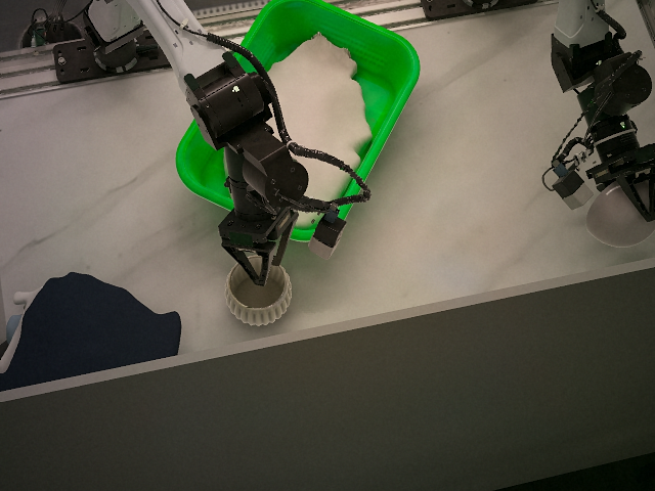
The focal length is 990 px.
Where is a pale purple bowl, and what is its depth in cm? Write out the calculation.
Pixel: (614, 209)
Endpoints: (595, 199), (638, 243)
Size in pixels = √((638 − 595)² + (243 − 199)²) = 62 px
Real size ≈ 9.3 cm
Depth = focal length × real size / size in pixels = 990 × 9.3 / 62 = 148.5 cm
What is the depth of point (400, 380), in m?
0.614
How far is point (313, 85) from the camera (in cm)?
154.5
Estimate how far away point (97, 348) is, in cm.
133.7
